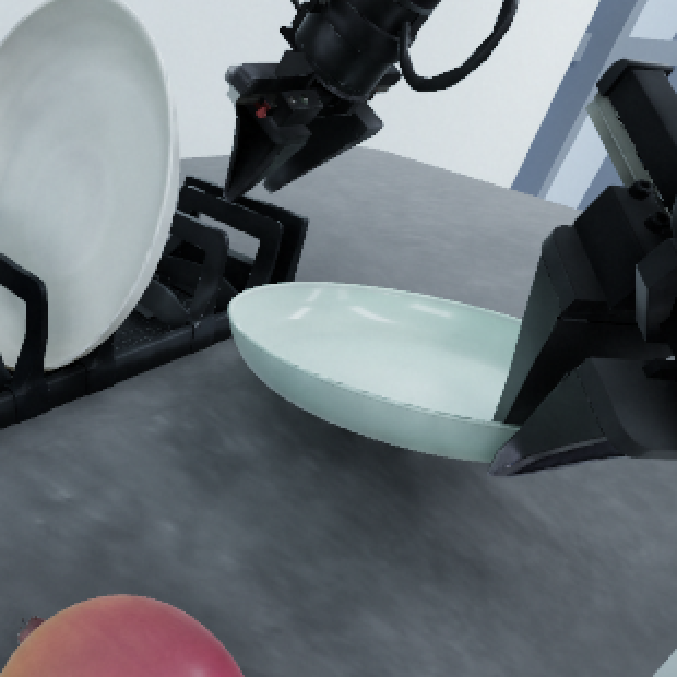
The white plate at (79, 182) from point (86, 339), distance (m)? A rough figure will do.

0.09 meters

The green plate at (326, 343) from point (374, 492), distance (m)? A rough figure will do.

0.09 meters

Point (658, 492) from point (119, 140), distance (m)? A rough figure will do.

0.37 meters

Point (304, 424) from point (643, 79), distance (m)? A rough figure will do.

0.21 meters

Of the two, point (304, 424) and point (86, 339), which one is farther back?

Point (304, 424)

